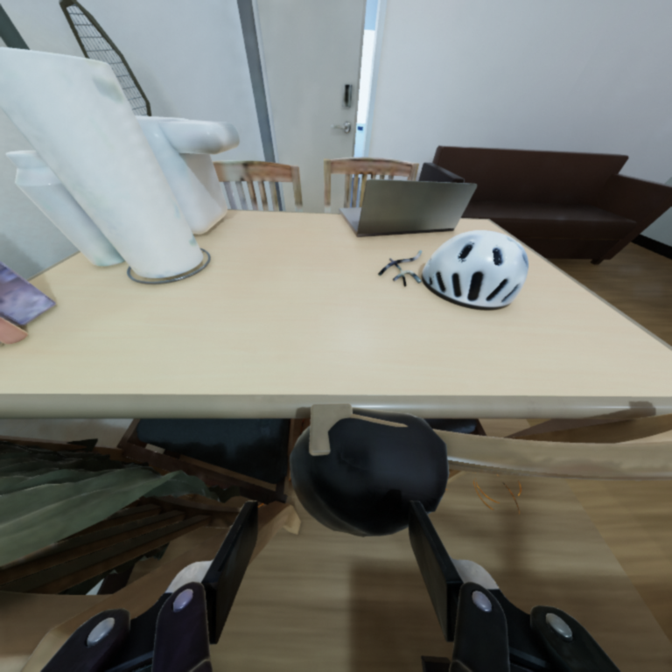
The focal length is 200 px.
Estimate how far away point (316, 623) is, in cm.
59.8
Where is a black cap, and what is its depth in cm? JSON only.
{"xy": [409, 465], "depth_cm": 12.7}
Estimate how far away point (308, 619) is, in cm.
60.2
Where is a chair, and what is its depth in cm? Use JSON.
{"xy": [341, 165], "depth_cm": 97.5}
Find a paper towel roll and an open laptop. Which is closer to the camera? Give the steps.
Paper towel roll: pixel (117, 179), depth ≈ 30.4 cm
Open laptop: pixel (389, 200), depth ≈ 54.8 cm
Comparison: 30.4 < 54.8
Closer to the camera: paper towel roll
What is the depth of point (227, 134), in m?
0.468
